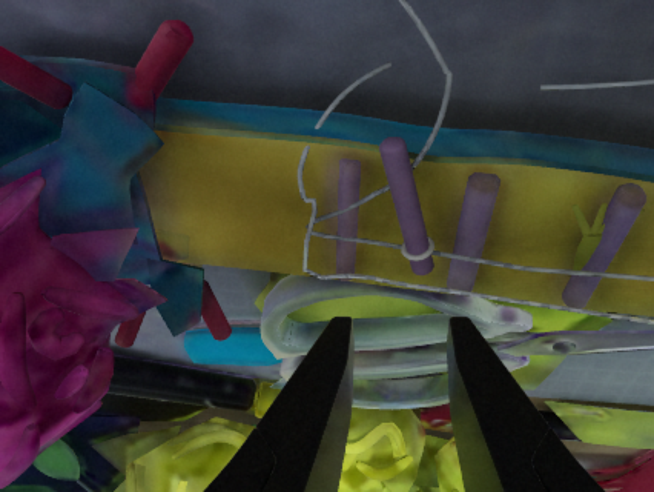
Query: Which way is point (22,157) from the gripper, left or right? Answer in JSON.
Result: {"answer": "left"}
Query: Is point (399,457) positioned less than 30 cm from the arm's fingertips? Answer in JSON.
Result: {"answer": true}
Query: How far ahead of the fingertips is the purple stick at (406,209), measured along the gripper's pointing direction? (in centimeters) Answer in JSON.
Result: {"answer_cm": 2.3}
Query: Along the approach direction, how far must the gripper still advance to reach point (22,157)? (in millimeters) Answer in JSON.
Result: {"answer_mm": 19}
